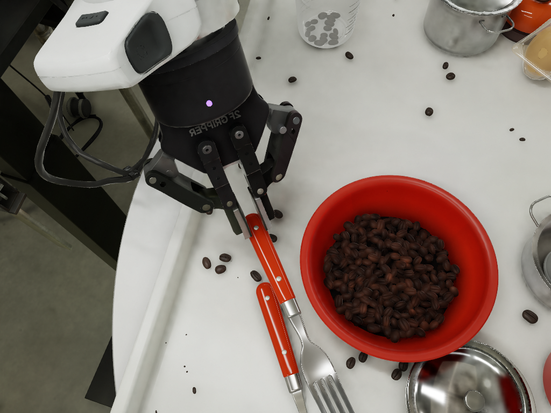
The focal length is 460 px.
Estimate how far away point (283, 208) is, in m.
0.473
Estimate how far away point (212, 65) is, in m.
0.283
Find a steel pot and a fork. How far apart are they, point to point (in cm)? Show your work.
Steel pot: at (451, 38), depth ≈ 52.4 cm
Fork: at (315, 363), depth ≈ 36.4 cm
Difference in the image plane ≈ 35.9 cm
Depth difference = 52.4 - 36.4 = 16.0 cm
Straight-line distance = √(difference in the image plane² + depth difference²) = √(35.9² + 16.0²) = 39.3 cm
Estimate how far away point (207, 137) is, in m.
0.332
